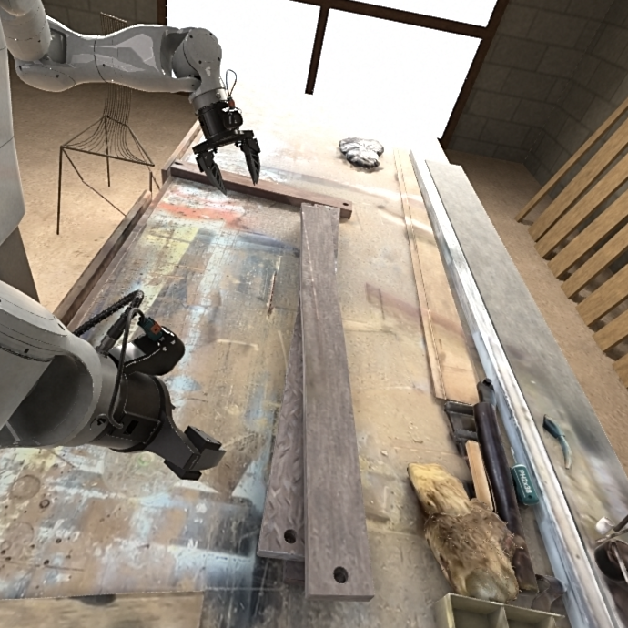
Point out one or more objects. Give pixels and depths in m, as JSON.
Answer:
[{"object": "long tan moulding", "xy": [431, 297], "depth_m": 0.985}, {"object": "long whitish strip", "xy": [564, 532], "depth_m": 0.592}, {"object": "grey plank", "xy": [340, 542], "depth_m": 0.483}, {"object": "wooden slat", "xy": [57, 622], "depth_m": 0.390}]

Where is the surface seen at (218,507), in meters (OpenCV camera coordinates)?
(-0.124, 0.251, 0.534)

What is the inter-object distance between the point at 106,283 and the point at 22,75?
45.7 cm

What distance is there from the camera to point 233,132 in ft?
2.906

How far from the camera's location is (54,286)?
174.2 centimetres

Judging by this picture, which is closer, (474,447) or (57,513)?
(57,513)

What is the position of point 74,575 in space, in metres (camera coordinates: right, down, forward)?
(-0.267, 0.291, 0.440)

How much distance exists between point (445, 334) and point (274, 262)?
39.8 centimetres

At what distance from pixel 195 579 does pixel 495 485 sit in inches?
16.71

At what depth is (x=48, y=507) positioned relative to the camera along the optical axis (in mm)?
484

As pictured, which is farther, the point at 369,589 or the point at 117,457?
the point at 117,457

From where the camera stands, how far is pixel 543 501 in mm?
623

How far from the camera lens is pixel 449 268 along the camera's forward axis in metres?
1.106

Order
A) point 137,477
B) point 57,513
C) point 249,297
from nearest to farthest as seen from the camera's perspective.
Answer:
point 57,513
point 137,477
point 249,297

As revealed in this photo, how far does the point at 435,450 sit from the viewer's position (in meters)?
0.681

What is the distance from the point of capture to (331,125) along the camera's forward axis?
179.9cm

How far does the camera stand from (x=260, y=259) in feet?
3.187

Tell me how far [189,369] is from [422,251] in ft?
2.301
